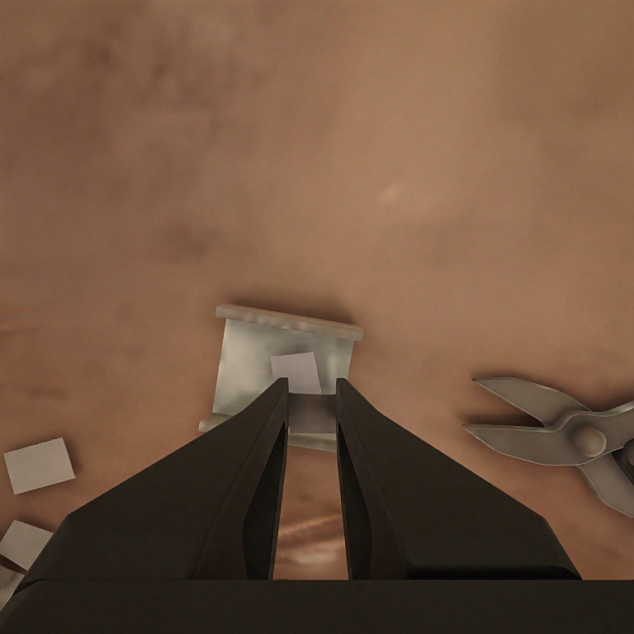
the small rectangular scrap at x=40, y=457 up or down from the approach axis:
down
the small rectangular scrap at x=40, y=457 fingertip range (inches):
5.1
